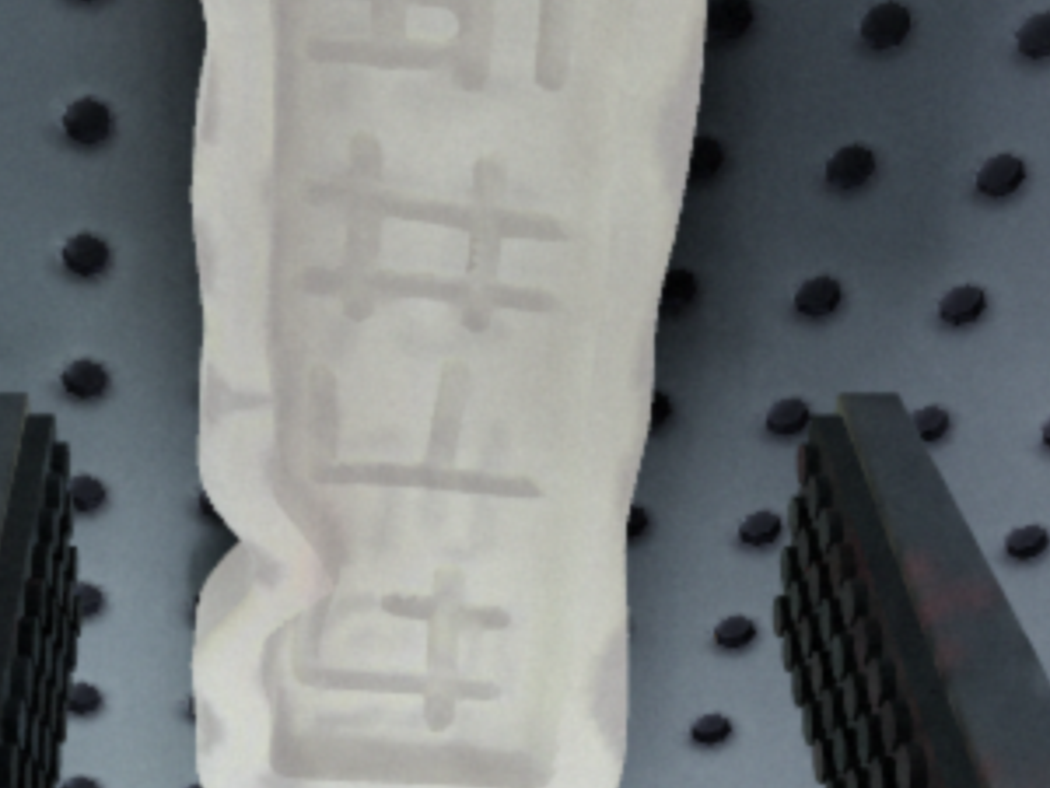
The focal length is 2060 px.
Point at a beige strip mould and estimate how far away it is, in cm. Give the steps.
Location: (456, 401)
Edges: (203, 292), (660, 292)
Apparent span = 660 − 203 = 457 px
True span ≈ 3.7 cm
Distance = focal length × true span / apparent span = 2060 × 3.7 / 457 = 16.7 cm
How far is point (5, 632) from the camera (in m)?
0.13
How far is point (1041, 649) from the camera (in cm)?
20.5
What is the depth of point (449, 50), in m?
0.16
